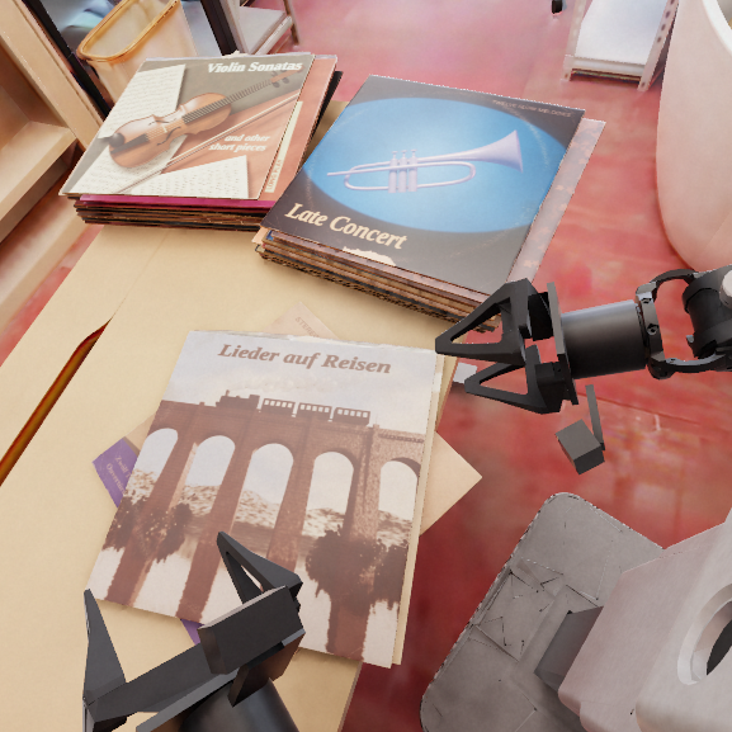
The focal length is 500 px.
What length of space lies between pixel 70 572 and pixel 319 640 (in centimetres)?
28.0

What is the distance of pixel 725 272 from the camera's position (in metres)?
0.37

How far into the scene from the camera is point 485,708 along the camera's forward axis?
0.82 m

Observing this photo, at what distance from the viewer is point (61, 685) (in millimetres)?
469

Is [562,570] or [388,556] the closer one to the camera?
[388,556]

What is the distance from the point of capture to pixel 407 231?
59.5 cm

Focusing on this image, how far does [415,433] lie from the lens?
20.76 inches

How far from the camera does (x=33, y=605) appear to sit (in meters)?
0.51

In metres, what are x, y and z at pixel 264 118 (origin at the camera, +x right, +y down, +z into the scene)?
(-0.148, -0.361, 0.739)

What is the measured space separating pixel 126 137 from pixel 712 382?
140.1 centimetres

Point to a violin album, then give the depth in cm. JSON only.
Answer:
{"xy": [236, 109], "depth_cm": 76.0}

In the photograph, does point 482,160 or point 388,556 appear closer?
point 388,556

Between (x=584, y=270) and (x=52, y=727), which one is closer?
(x=52, y=727)

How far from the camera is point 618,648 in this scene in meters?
0.43

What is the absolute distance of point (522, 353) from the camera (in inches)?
14.75

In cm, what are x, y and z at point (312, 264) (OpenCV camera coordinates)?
(-6.6, -12.6, 62.6)

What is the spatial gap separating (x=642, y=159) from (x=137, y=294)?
65.86 inches

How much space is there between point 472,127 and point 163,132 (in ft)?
1.50
